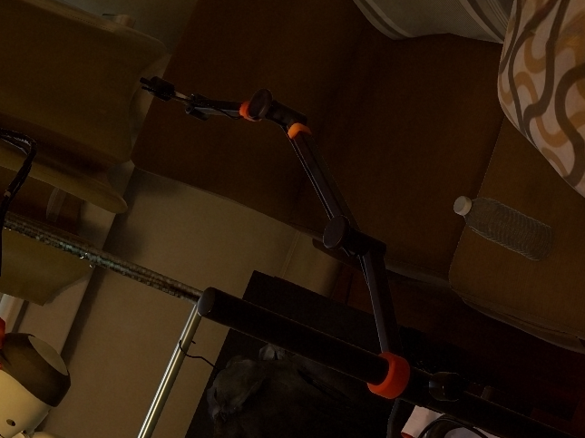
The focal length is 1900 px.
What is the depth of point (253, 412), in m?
3.146
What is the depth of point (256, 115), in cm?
245.9
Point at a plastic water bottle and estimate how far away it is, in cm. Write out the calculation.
Location: (512, 232)
Edge pixels: (501, 245), (518, 211)
Span in the image = √((518 − 501)² + (245 − 211)²) = 38 px
True span ≈ 6.1 cm
Depth = focal length × true span / span in the image = 1900 × 6.1 / 38 = 305.0 cm
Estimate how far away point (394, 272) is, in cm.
368.3
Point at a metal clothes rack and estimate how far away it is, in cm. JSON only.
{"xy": [165, 386], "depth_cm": 314.0}
